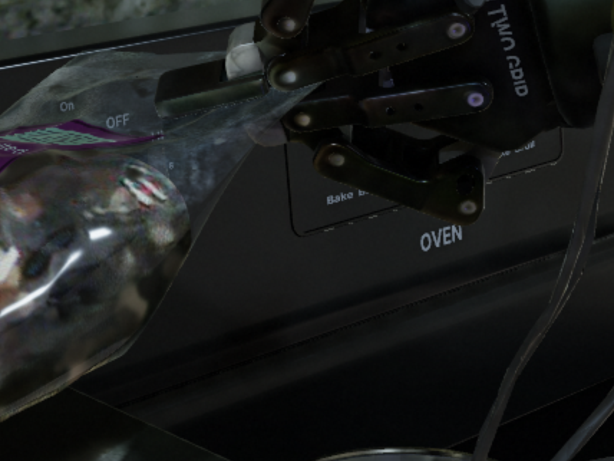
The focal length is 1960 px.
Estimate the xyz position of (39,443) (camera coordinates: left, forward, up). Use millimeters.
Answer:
(88, 653, -70)

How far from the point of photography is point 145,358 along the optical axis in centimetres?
99.7

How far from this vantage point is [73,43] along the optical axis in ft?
3.163

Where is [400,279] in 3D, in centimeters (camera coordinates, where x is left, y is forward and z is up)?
(-5.4, 113.1, -2.8)

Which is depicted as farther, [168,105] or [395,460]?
[395,460]

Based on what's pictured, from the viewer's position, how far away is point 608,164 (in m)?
1.265

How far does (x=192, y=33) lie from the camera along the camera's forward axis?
100.1 centimetres

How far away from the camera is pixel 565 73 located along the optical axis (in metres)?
0.590

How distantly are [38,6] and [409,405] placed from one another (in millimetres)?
336

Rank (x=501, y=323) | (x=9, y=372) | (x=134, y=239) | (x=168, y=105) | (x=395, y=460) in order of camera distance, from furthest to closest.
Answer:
(x=501, y=323) > (x=395, y=460) > (x=168, y=105) > (x=134, y=239) > (x=9, y=372)

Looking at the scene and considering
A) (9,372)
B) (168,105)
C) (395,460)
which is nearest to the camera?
(9,372)

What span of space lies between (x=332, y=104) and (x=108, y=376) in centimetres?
38.6

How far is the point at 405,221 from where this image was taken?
1.129m

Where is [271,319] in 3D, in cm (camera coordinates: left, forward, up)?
(1.9, 105.9, -4.8)

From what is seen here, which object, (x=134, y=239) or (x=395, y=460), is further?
(x=395, y=460)

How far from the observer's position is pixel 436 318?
1190 millimetres

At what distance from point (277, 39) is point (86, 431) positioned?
0.488 ft

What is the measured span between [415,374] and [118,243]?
61.7 centimetres

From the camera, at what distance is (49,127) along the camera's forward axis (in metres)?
0.649

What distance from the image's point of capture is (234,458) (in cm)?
108.0

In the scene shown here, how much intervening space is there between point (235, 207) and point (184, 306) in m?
0.060

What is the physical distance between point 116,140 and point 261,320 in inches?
17.04
